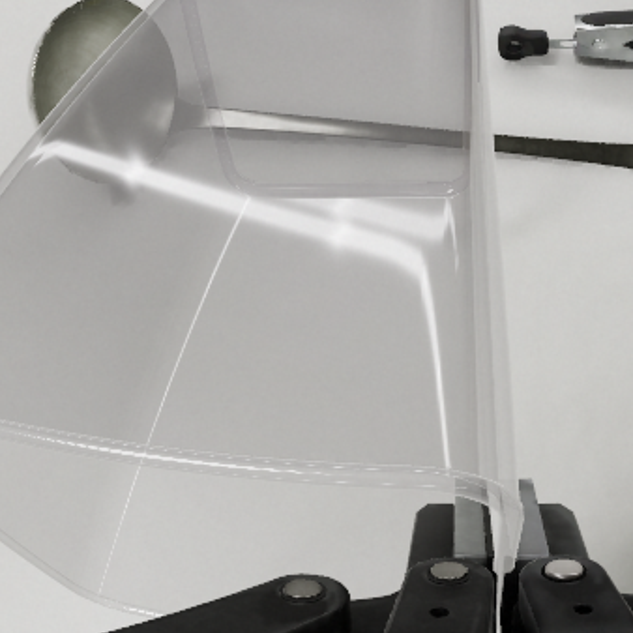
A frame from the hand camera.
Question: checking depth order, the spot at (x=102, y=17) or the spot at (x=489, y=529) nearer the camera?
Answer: The spot at (x=489, y=529).

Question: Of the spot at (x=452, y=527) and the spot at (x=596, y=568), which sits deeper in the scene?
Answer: The spot at (x=452, y=527) sits farther back.

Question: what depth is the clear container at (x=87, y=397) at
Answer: It's about 8.3 cm away.

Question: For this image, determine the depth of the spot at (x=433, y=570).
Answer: Maybe 8.5 cm.

